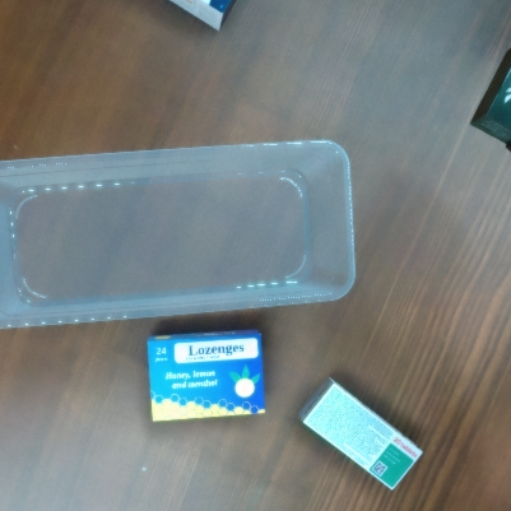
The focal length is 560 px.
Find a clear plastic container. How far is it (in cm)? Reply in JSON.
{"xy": [222, 218], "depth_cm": 54.8}
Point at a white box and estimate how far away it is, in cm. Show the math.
Pixel: (358, 436)
Endpoints: (312, 396), (407, 470)
Apparent size = sqrt((407 - 312)^2 + (470 - 396)^2) = 120 px
Actual size ≈ 12.2 cm
Distance from the camera = focal length * actual size / apparent size = 560 * 12.2 / 120 = 56.9 cm
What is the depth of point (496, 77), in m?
0.416
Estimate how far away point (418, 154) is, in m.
0.557
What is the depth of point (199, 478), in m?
0.573
